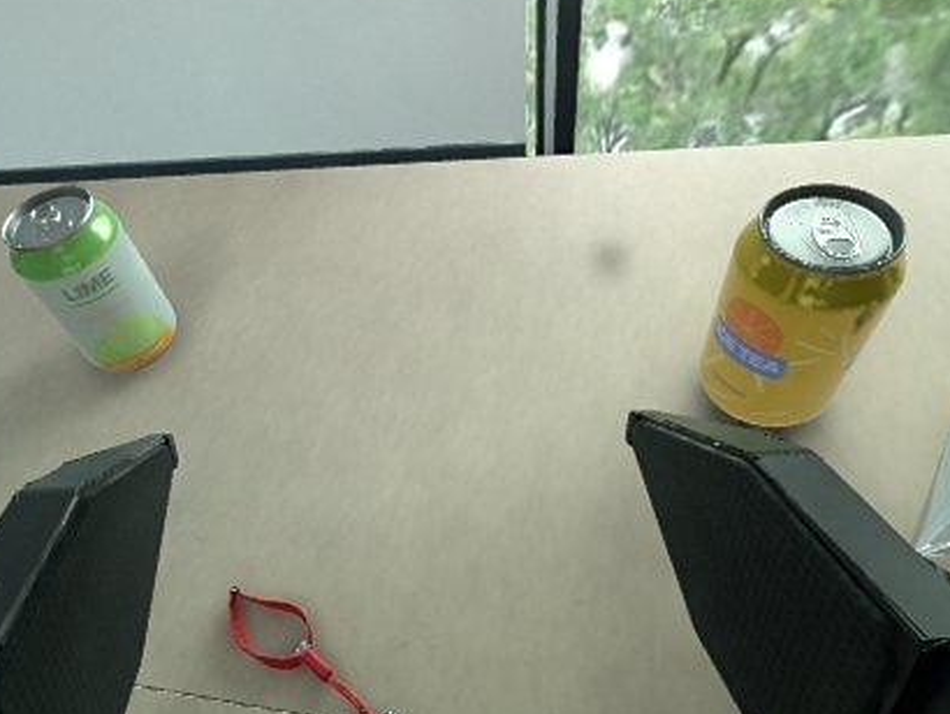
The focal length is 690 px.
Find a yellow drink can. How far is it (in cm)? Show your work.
Pixel: (770, 316)
Endpoints: (729, 412), (862, 190)
Size in pixels = sqrt((862 - 729)^2 + (412 - 190)^2) = 259 px
Real size: about 11.7 cm
Distance from the camera = focal length * real size / size in pixels = 690 * 11.7 / 259 = 31.2 cm
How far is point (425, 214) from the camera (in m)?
0.512
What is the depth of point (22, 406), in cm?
46.8
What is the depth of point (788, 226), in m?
0.295
